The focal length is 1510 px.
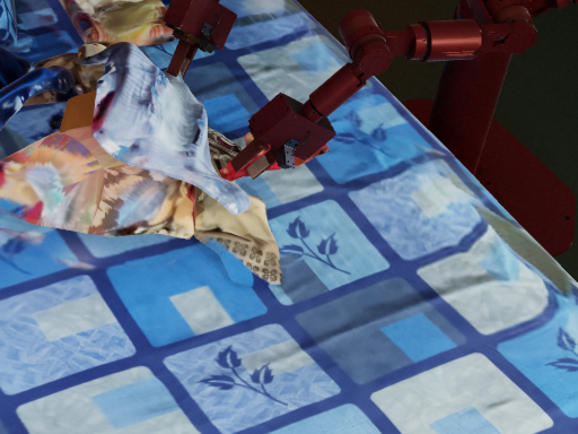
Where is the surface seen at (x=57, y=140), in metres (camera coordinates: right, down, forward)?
(-0.397, -0.131, 2.595)

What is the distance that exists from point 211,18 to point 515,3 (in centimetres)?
54.6

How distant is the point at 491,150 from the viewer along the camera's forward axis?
3531 millimetres

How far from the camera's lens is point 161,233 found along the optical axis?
2.54 meters

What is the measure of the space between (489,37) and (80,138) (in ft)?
2.35

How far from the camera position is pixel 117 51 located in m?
2.59

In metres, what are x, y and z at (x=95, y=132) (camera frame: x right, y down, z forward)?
(-0.319, -0.138, 2.492)

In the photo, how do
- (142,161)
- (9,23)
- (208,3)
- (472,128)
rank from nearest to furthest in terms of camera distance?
1. (142,161)
2. (208,3)
3. (9,23)
4. (472,128)

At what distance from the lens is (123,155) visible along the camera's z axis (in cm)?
249.3

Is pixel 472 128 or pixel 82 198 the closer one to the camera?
pixel 82 198

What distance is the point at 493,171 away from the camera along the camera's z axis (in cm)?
347.9

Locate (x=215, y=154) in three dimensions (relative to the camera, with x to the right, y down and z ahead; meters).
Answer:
(-0.131, -0.111, 2.686)

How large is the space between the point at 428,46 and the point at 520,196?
40.43 inches

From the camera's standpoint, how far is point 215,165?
267.5cm

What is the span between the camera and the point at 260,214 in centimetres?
262.5

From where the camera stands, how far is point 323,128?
98.20 inches

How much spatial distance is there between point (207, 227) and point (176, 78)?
0.977 feet

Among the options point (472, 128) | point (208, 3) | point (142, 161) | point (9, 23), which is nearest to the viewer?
point (142, 161)

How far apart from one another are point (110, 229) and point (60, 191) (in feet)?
0.36

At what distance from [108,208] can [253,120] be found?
0.29 metres

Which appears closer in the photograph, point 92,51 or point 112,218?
point 112,218

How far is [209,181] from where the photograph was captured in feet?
8.31

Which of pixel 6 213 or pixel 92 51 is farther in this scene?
pixel 92 51
